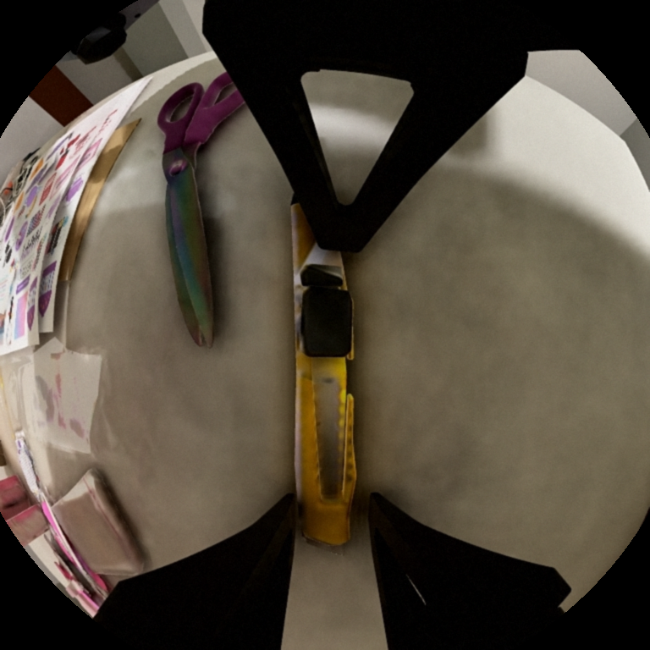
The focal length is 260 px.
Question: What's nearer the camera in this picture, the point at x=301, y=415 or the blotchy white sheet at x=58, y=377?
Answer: The point at x=301, y=415

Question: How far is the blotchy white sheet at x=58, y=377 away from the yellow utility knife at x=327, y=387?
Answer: Roughly 17.8 centimetres

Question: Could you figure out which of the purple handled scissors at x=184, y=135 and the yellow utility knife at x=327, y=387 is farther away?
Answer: The purple handled scissors

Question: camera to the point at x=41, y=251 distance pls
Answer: Roughly 11.0 centimetres

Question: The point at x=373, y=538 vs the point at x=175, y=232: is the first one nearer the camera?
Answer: Yes

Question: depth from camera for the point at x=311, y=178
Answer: Roughly 6.1 centimetres

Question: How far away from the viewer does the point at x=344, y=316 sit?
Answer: Roughly 8.2 centimetres

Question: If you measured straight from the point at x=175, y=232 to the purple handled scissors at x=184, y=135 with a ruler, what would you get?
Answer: Roughly 7.0 centimetres

